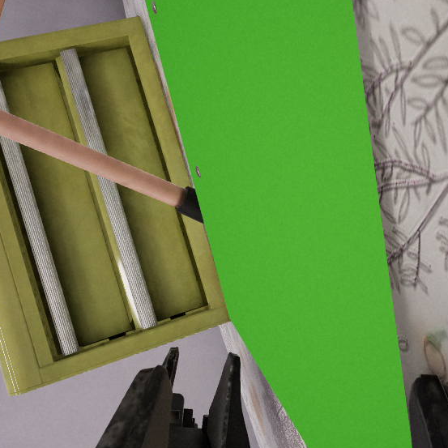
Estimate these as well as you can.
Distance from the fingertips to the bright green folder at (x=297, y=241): 6 centimeters.
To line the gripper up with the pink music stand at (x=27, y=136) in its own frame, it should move 15 centimeters left and 2 centimeters down.
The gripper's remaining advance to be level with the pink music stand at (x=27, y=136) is 21 centimeters.
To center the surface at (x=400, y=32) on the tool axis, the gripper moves 2 centimeters right and 8 centimeters up.
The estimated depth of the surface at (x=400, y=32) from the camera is 9 centimeters.
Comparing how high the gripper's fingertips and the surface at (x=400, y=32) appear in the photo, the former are lower.
